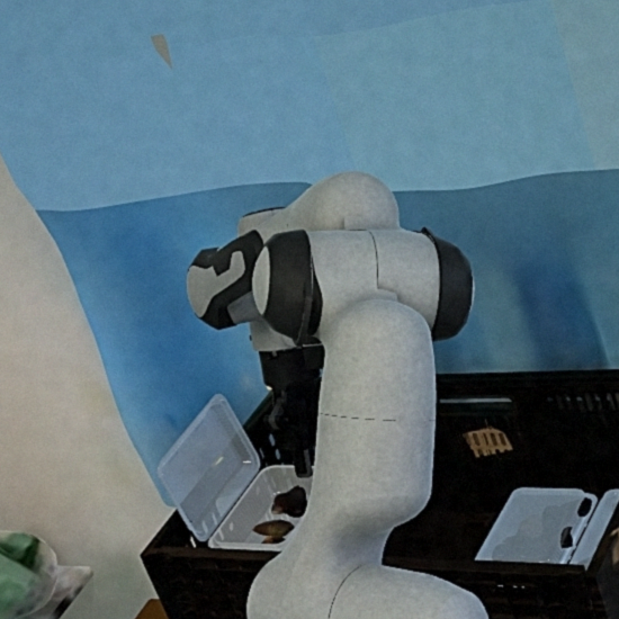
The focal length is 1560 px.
Need to know if the flat rectangular container near column 537, row 518 is further from the camera than the point at column 285, row 298.
(a) No
(b) Yes
Answer: b
Work out which of the point at column 460, row 581 and the point at column 297, row 504 is closer to the camera.
(a) the point at column 460, row 581
(b) the point at column 297, row 504
Answer: a
What is the distance between the camera and the point at column 281, row 577?
(a) 4.8 feet
(b) 7.1 feet
Answer: a
Estimate how far from the lens the point at column 307, row 338 is.
(a) 6.5 feet
(b) 3.3 feet
Answer: a
What's the depth of the point at column 7, row 548 in this frame?
(a) 16.9 feet
(b) 9.3 feet
Answer: b
Looking at this photo, what's the depth of the point at column 48, row 576?
(a) 9.2 feet
(b) 4.8 feet
(c) 17.5 feet
(d) 2.6 feet
Answer: a
